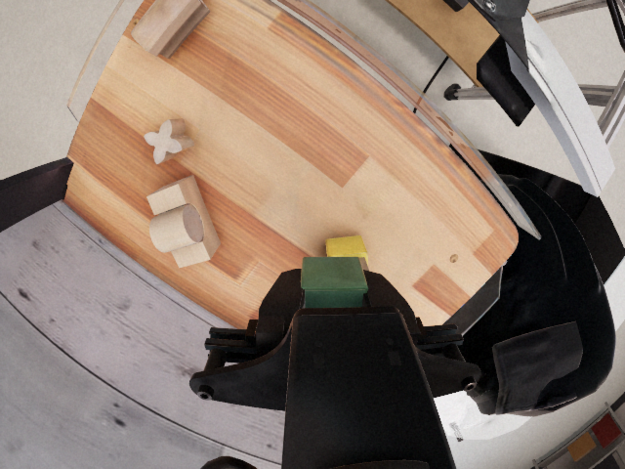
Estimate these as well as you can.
[request] Which of the wooden cylinder at <168, 225> and point <439, 404> is at the front, depth-wise?
[reply] wooden cylinder at <168, 225>
[request] Which of the wooden block at <190, 194> and point <345, 397> is at the front, depth-wise?
[reply] point <345, 397>
[request] Which of the wooden plus at <173, 133> and point <265, 352> is at the front, depth-wise?
[reply] point <265, 352>
[request] Which of point <198, 299> and point <210, 229> is at the front, depth-wise?
[reply] point <210, 229>
[request] Next, the distance between point <265, 352> and the wooden plus at <173, 133>. Report lengths in millimetres.
[reply] 160
[request] Estimate depth: point <564, 255>. Report lengths in millimetres.
[reply] 252
[request] Give an estimate of the distance between the wooden block at <190, 194> and the wooden cylinder at <168, 225>. Report lengths in millimetres.
[reply] 29
